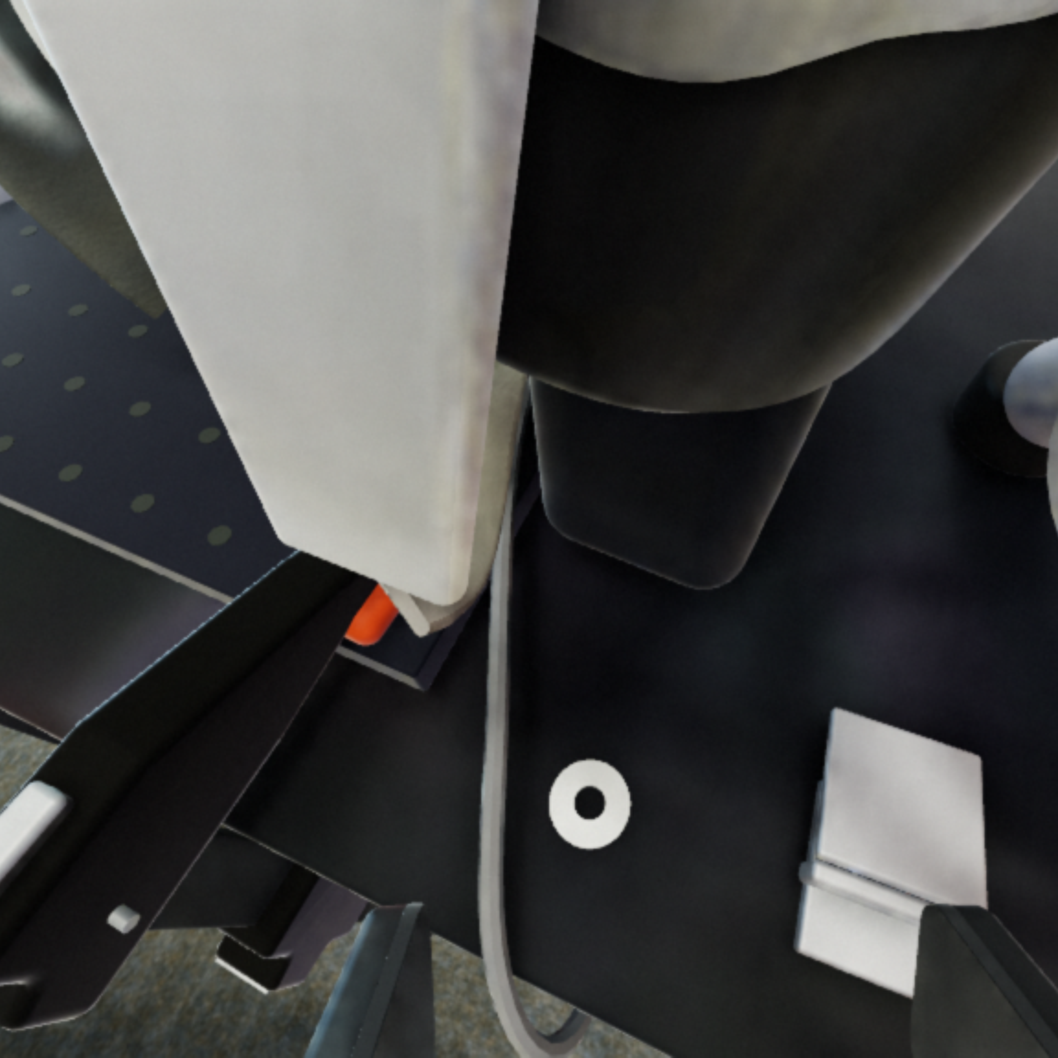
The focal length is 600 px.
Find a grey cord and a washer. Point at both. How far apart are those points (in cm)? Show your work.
Grey cord: pixel (489, 844), depth ≈ 12.1 cm
Washer: pixel (603, 776), depth ≈ 13.6 cm
Difference across the image ≈ 2.4 cm
Depth difference = 13.6 − 12.1 = 1.5 cm
Straight-line distance = √(difference across the image² + depth difference²) = √(2.4² + 1.5²) = 2.8 cm
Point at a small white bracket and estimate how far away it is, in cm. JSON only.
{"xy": [871, 832], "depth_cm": 12.0}
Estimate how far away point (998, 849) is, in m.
0.132
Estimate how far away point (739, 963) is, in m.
0.120
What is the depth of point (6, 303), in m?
0.200
